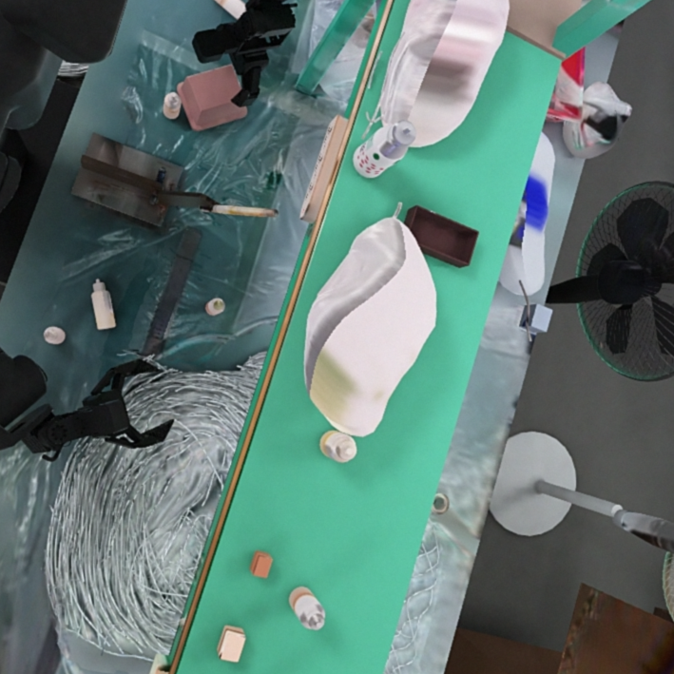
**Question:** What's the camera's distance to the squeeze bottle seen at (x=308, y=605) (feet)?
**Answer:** Approximately 3.2 feet

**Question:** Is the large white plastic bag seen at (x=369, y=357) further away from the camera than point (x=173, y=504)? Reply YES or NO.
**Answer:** NO

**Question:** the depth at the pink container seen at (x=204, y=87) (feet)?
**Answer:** Approximately 4.8 feet

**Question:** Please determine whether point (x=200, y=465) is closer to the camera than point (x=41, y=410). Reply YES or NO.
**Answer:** NO

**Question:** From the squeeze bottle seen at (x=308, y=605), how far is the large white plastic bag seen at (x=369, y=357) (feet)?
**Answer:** Approximately 1.2 feet

